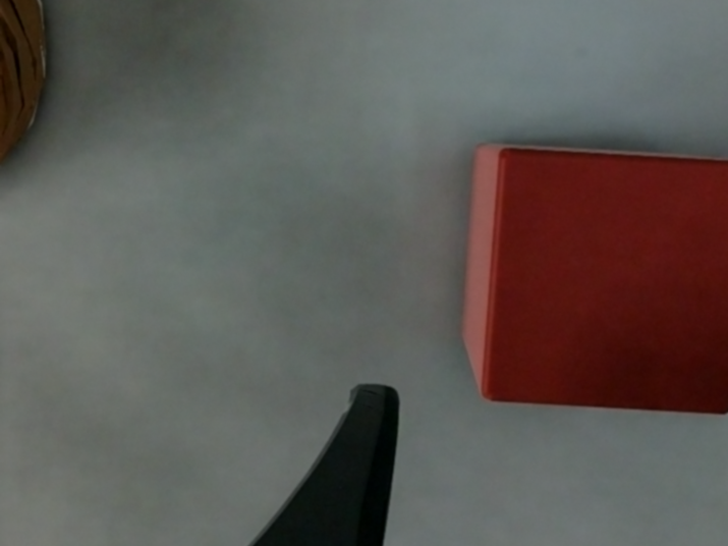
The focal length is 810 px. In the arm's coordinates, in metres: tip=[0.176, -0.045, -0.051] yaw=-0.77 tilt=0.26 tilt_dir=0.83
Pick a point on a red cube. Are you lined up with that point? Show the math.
Red cube: pixel (641, 246)
Going straight down, the gripper lands at: (607, 379)
Error right in the image ≈ 0.003 m
Error up in the image ≈ 0.027 m
Image right, in the arm's axes = (cos(yaw), sin(yaw)) = (cos(-0.77), sin(-0.77)) = (0.718, -0.696)
Image up, in the arm's axes = (-sin(yaw), cos(yaw)) = (0.696, 0.718)
Move = error right * image right + error up * image up = 0.003 * (0.718, -0.696) + 0.027 * (0.696, 0.718) = (0.021, 0.017) m
New position = tip + move = (0.176, -0.045) + (0.021, 0.017) = (0.197, -0.028) m
Length of the move = sqrt(0.021^2 + 0.017^2) = 0.027 m
Lined up (within 0.02 m)? 0.027 >= 0.02, so no
